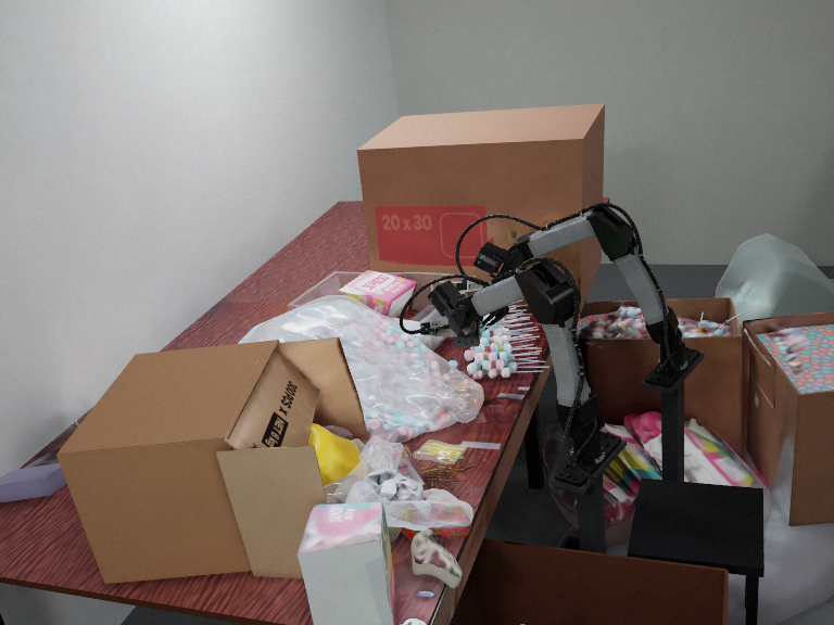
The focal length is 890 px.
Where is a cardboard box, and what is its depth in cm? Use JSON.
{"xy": [168, 469], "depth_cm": 169.1}
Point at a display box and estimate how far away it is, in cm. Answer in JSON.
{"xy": [341, 562], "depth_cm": 156.0}
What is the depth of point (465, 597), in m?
2.056
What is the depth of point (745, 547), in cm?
205.6
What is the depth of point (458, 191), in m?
2.696
